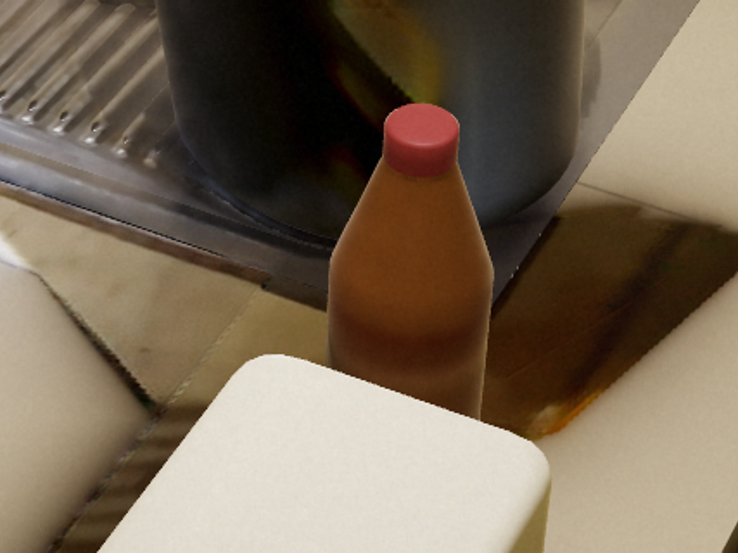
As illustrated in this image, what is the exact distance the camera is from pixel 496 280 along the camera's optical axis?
4.518 ft

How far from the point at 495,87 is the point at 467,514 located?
0.464 meters

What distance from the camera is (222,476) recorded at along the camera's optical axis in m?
0.926

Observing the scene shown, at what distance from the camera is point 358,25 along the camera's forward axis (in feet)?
4.292

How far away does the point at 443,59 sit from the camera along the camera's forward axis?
132.7 cm

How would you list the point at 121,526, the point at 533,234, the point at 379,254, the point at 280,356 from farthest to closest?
the point at 533,234
the point at 379,254
the point at 280,356
the point at 121,526

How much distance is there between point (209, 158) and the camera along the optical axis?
1422mm

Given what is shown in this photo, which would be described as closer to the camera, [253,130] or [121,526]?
[121,526]

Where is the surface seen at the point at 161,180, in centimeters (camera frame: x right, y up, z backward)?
(-10.3, 4.7, -144.2)

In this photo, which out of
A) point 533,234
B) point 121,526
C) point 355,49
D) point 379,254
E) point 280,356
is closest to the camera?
point 121,526

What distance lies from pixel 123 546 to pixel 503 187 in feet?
1.747

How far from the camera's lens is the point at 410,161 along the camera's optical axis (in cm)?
114.9

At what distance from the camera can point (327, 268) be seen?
1.378 metres

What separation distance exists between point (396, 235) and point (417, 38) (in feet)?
0.577

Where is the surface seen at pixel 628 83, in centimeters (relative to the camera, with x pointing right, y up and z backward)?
(13.4, 9.9, -150.2)

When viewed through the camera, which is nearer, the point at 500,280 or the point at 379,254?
the point at 379,254

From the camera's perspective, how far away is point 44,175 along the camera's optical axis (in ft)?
4.665

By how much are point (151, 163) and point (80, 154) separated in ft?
0.118

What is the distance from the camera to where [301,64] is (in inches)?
52.42

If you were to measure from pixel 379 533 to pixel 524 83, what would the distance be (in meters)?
0.490

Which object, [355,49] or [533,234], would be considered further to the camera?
[533,234]

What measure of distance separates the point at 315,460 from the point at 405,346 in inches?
10.08

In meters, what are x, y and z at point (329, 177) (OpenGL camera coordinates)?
(-0.019, 0.047, -1.374)
